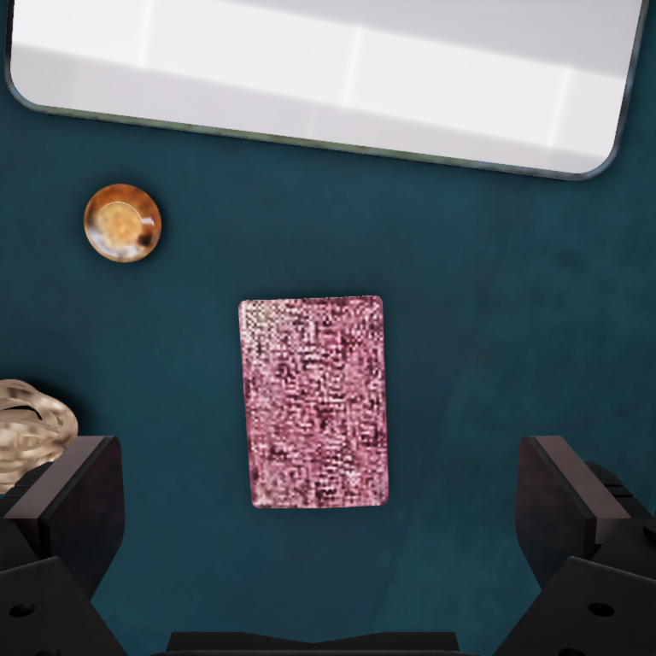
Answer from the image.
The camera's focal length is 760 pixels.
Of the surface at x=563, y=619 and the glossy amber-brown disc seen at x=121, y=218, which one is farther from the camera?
The glossy amber-brown disc seen at x=121, y=218

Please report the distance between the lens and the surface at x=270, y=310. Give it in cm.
~30.1 cm

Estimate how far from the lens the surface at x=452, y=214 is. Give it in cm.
~29.3 cm

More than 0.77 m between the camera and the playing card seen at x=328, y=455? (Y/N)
N

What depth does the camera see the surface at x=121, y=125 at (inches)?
~11.5 in

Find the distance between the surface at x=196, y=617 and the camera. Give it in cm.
~33.2 cm

